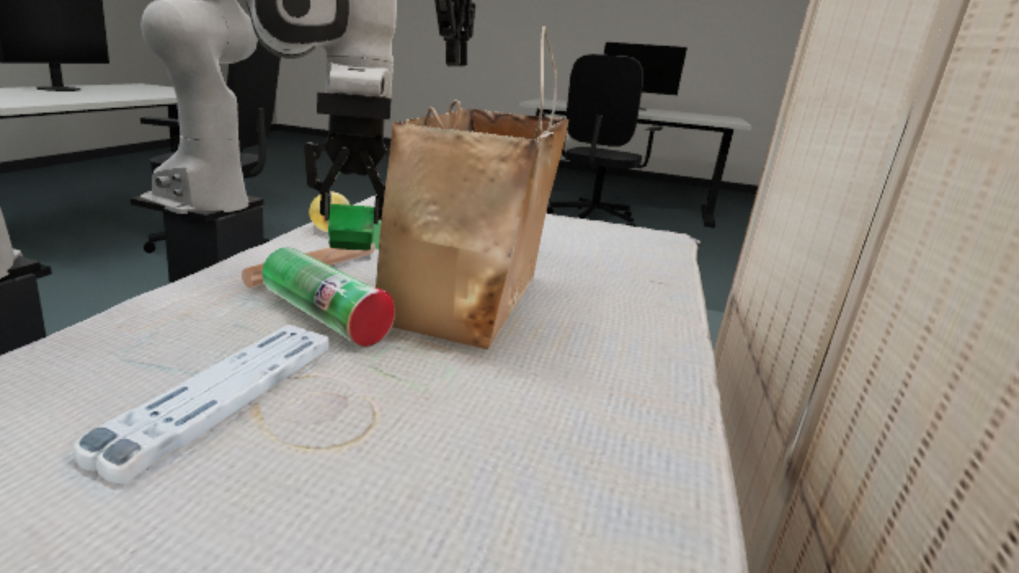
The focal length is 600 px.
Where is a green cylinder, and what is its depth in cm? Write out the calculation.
Location: (368, 306)
Edge pixels: (316, 318), (339, 271)
Apparent size = √((339 − 316)² + (318 − 271)²) = 52 px
Actual size ≈ 6.6 cm
Distance = focal length × actual size / apparent size = 600 × 6.6 / 52 = 76.2 cm
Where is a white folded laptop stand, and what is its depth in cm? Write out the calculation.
Location: (209, 404)
Edge pixels: (85, 468), (328, 338)
Apparent size = √((328 − 85)² + (468 − 338)²) = 276 px
Actual size ≈ 27.7 cm
Distance = focal length × actual size / apparent size = 600 × 27.7 / 276 = 60.2 cm
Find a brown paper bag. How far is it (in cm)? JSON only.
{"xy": [462, 219], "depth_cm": 68.4}
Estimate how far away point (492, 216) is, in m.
0.672
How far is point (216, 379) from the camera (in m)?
0.601
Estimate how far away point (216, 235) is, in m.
1.182
